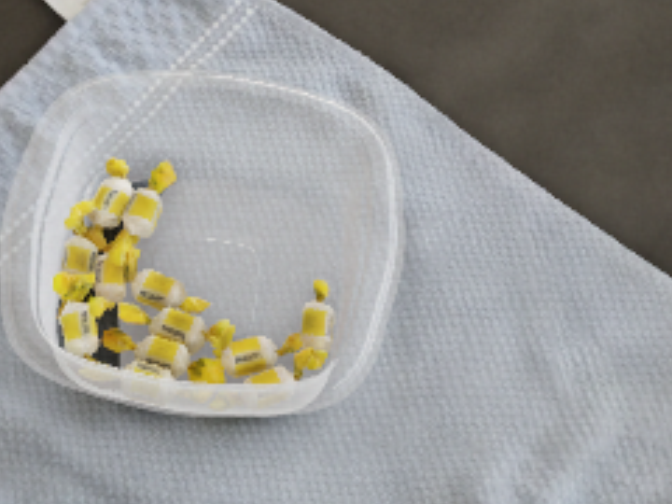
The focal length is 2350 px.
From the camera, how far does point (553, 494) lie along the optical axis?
41.61 inches

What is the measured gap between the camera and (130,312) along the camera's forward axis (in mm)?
1074

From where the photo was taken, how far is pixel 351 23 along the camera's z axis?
1.182 m

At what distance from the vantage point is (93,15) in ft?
3.829

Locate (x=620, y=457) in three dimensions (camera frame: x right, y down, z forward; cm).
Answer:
(12.7, 9.2, 107.4)

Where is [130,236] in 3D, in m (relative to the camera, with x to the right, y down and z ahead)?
(-0.096, -0.007, 1.099)

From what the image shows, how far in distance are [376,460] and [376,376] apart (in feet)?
0.138

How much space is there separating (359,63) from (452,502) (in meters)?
0.236

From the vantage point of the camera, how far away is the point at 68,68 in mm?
1152

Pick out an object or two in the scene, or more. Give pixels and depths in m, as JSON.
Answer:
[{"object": "candy", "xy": [88, 334], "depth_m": 1.068}, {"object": "sweet", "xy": [152, 284], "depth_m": 1.083}, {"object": "clear plastic container", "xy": [245, 242], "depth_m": 1.113}]

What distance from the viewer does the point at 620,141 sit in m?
1.159

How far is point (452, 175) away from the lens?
3.735 feet

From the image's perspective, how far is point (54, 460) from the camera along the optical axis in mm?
1051
